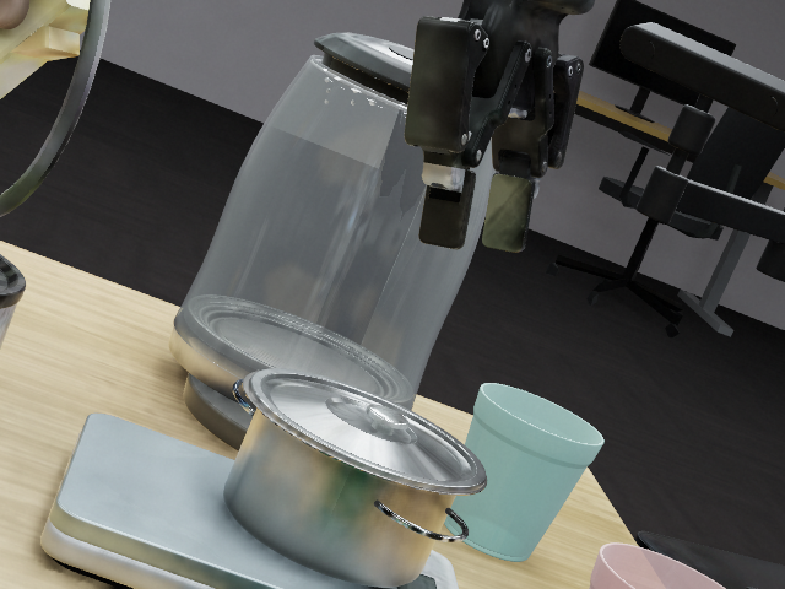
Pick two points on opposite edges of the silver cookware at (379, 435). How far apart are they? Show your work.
Physical span ~ 11.8 cm
Edge pixels: (250, 378), (484, 482)
Apparent span = sqrt((484 - 250)**2 + (482 - 378)**2) = 256 px
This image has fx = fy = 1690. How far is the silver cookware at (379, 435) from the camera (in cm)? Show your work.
Depth = focal length * physical span / apparent span = 1690 * 11.8 / 256 = 77.9 cm
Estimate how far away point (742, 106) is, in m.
1.333
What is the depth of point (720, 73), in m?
1.340
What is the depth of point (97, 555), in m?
0.708
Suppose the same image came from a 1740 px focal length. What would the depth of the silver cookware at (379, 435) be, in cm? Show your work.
Depth = focal length * physical span / apparent span = 1740 * 11.8 / 256 = 80.2 cm
